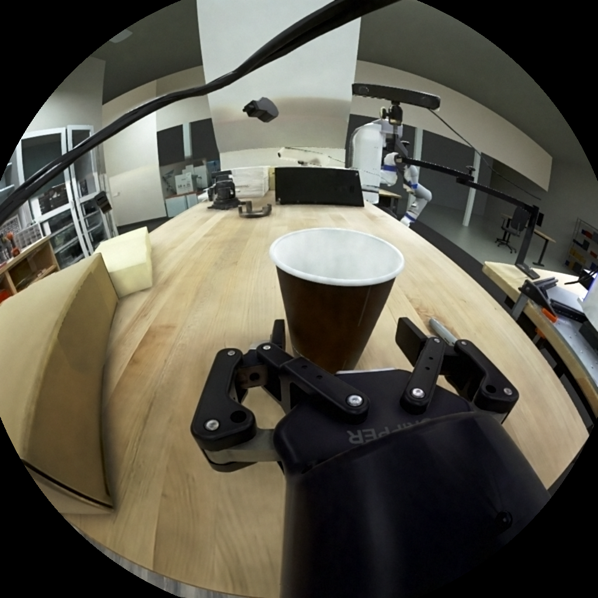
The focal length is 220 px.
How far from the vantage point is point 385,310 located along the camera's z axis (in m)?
0.26

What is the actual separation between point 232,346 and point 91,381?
0.15 m

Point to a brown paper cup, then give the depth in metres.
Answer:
[341, 310], 0.122 metres

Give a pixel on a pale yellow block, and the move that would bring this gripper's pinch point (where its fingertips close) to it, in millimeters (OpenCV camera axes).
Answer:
(132, 278), offset (-295, -51, 107)

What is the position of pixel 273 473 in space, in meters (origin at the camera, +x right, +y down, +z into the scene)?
(-0.017, 0.117, 0.115)

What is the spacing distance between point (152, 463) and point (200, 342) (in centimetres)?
13.2

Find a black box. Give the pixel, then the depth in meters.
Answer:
(334, 191), 0.742 meters

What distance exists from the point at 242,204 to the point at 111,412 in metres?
0.83

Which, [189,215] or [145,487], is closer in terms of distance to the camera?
[145,487]

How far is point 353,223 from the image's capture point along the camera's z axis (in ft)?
1.91

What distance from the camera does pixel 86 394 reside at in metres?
0.11

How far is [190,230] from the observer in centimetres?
54.7

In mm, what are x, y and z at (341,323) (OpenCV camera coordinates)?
(25, 14, 129)

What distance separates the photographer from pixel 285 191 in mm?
737

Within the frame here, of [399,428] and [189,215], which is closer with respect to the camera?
[399,428]

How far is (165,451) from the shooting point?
0.384 feet

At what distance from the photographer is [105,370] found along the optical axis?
168 mm

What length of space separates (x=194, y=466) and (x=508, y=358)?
0.34 meters

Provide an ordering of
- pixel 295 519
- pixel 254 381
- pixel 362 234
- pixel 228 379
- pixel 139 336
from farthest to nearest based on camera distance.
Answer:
1. pixel 139 336
2. pixel 362 234
3. pixel 254 381
4. pixel 228 379
5. pixel 295 519

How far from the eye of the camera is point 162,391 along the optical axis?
16.1 cm
